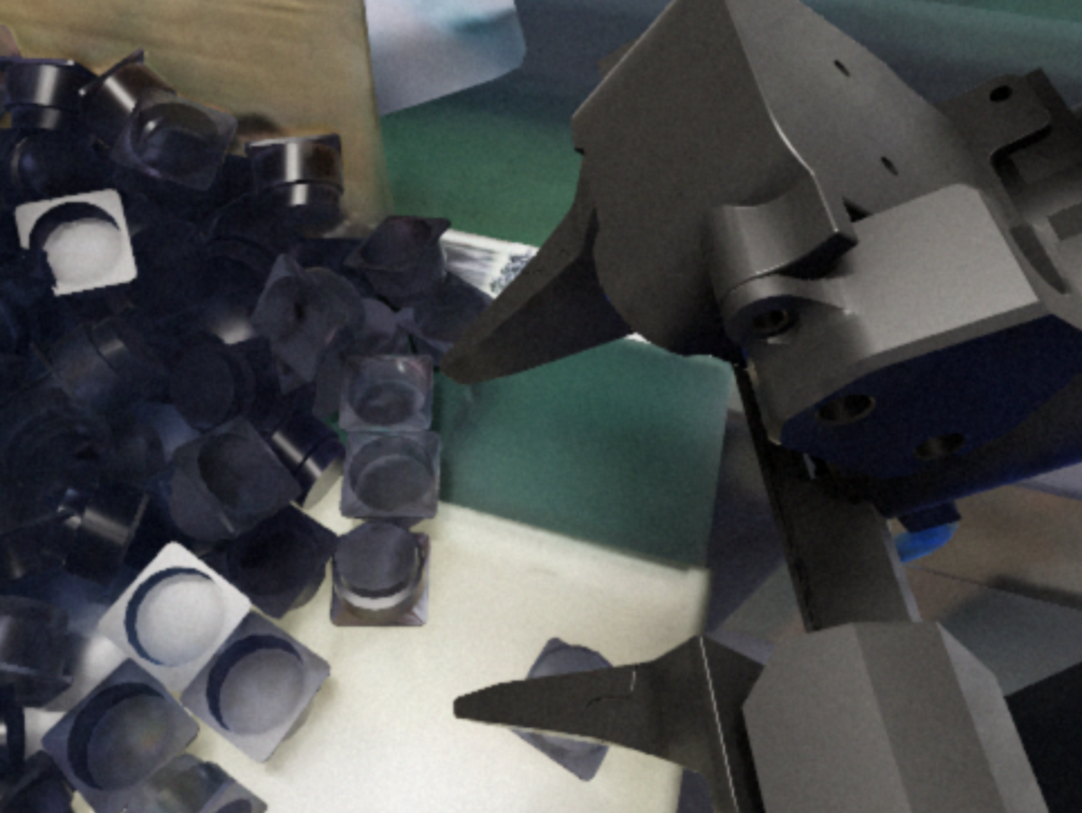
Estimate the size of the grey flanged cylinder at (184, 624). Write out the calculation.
True span ≈ 4.4 cm
Edge pixels: (132, 581), (217, 651)
Span in the image = √((217 - 132)² + (651 - 581)²) = 110 px
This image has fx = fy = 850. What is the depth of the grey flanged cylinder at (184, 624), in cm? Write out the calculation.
Depth = focal length · true span / span in the image = 850 · 4.4 / 110 = 34.0 cm
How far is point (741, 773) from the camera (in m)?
0.123
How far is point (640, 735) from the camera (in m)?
0.145
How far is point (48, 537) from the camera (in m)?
0.323
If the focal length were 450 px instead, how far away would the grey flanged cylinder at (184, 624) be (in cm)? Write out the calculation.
Depth = focal length · true span / span in the image = 450 · 4.4 / 110 = 18.0 cm
